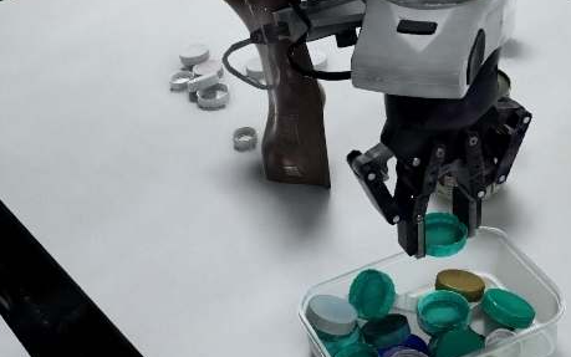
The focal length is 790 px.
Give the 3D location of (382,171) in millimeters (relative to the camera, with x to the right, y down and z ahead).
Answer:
(65, -5, 539)

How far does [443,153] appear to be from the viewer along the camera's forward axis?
0.534 meters

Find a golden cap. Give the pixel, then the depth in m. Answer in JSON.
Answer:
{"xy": [453, 282], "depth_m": 0.650}

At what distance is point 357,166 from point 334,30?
95 millimetres

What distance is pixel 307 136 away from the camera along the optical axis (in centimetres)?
77.3

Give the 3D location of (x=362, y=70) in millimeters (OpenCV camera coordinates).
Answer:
(42, -59, 441)

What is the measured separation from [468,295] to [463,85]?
26.3 centimetres

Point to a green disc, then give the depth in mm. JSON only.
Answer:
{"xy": [437, 224], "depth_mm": 624}

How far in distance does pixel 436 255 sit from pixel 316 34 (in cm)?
18.7

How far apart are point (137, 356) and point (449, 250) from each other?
281mm

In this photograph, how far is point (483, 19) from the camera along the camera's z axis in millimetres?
440

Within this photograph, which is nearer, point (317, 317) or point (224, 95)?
point (317, 317)

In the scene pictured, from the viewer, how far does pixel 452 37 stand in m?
0.434

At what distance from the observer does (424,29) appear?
0.440m

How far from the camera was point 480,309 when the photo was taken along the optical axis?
0.646 m

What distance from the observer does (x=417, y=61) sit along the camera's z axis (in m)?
0.430

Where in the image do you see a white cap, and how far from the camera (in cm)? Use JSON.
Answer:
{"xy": [341, 321], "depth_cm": 60.0}

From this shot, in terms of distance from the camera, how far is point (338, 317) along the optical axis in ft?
1.981

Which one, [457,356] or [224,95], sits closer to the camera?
[457,356]

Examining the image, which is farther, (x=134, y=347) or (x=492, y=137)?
(x=134, y=347)
